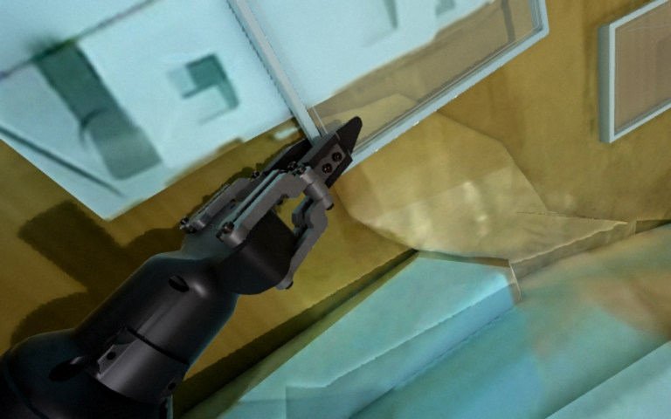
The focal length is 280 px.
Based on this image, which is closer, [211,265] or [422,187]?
[211,265]

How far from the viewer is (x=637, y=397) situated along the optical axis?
0.622 ft

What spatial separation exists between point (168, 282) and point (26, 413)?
5.1 centimetres

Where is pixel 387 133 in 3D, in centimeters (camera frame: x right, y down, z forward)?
(4.0, -5.8, 21.5)

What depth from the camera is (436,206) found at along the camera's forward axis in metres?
0.297

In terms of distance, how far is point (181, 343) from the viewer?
116 millimetres

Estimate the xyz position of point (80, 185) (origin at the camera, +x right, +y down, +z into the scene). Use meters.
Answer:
(-0.169, -0.016, 0.185)

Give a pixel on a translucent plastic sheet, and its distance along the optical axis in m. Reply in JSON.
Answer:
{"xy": [412, 175], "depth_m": 0.273}

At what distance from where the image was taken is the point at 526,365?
0.219m

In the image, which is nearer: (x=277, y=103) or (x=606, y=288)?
(x=277, y=103)

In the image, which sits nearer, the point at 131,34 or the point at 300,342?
the point at 131,34

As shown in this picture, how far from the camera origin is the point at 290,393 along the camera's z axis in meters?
0.235

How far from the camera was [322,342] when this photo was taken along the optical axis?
0.825ft

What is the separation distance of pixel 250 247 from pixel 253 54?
0.148 metres

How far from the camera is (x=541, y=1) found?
23.2cm

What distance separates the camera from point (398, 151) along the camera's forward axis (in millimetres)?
264

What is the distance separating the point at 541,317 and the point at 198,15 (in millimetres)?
382

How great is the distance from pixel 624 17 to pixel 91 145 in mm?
507
